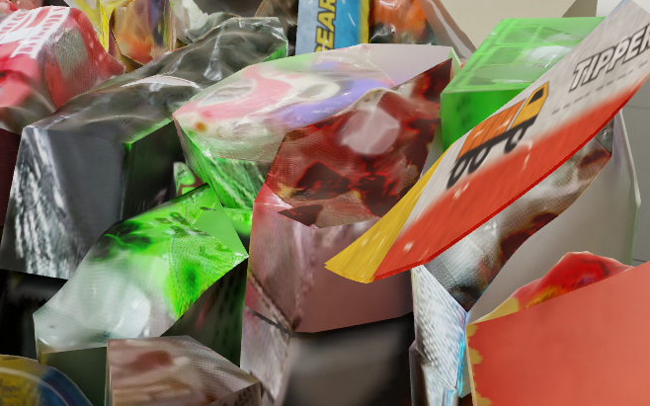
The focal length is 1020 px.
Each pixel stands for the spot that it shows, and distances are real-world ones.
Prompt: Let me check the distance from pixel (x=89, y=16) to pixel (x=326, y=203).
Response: 57.4 cm

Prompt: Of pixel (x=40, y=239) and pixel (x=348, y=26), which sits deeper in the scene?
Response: pixel (x=348, y=26)

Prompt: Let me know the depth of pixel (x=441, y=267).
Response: 43.8 cm

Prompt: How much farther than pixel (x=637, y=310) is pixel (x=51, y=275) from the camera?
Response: 27.9 cm

